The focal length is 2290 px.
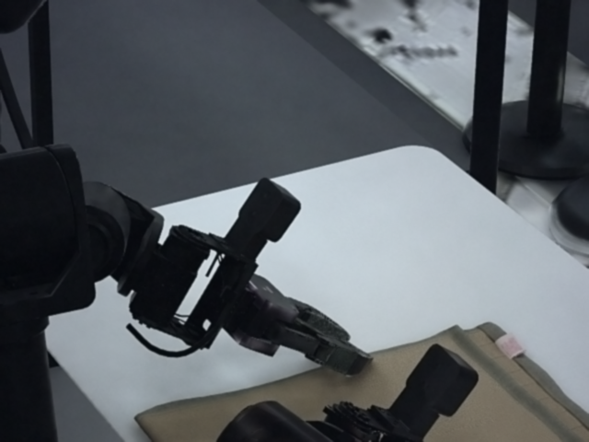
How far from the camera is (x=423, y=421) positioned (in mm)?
1971

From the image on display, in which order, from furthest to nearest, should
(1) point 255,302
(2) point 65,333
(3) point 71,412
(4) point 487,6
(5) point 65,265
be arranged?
(4) point 487,6
(3) point 71,412
(2) point 65,333
(1) point 255,302
(5) point 65,265

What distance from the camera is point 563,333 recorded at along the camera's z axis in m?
2.437

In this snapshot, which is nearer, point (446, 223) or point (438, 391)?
point (438, 391)

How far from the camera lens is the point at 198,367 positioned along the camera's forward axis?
2.372 m

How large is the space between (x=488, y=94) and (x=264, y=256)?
65.50 inches

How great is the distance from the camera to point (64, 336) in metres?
2.422

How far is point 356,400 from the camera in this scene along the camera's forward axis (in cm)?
230.5

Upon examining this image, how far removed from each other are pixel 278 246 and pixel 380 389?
1.063 feet

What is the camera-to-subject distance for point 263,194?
2.232 metres

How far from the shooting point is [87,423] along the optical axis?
3.697 metres

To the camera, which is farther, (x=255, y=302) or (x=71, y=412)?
(x=71, y=412)

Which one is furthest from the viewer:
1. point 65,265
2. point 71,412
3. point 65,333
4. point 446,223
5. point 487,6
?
point 487,6

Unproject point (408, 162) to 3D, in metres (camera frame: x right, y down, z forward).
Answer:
(0.137, -0.071, 2.772)

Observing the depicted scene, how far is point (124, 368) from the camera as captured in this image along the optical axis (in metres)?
2.369

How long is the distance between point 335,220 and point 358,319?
0.708 ft

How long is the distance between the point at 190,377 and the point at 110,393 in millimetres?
85

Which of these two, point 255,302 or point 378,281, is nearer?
point 255,302

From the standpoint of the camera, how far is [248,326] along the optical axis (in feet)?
7.376

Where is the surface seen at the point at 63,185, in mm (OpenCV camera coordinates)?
(-160, -25, 1594)

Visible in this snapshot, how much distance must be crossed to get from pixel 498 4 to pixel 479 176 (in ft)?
1.136

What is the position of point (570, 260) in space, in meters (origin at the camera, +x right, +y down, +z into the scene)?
(0.309, 0.044, 2.573)

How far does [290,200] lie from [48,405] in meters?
0.636
